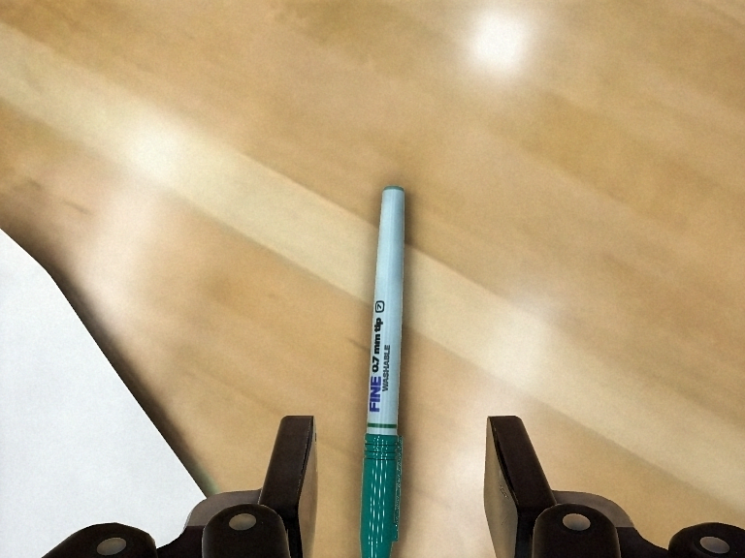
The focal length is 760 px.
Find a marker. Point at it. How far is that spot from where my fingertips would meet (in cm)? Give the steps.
Where the fingertips would meet: at (401, 448), depth ≈ 16.2 cm
Marker: at (388, 411), depth ≈ 26.3 cm
Forward = object depth − fingertip depth = 26.3 − 16.2 = 10.1 cm
Right of the fingertips ≈ -0.1 cm
Down from the fingertips ≈ 0.9 cm
Straight-line distance = √(forward² + right² + down²) = √(10.1² + (-0.1)² + 0.9²) = 10.1 cm
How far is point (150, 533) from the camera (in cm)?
26.2
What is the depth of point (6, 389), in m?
0.27
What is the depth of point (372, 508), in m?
0.26
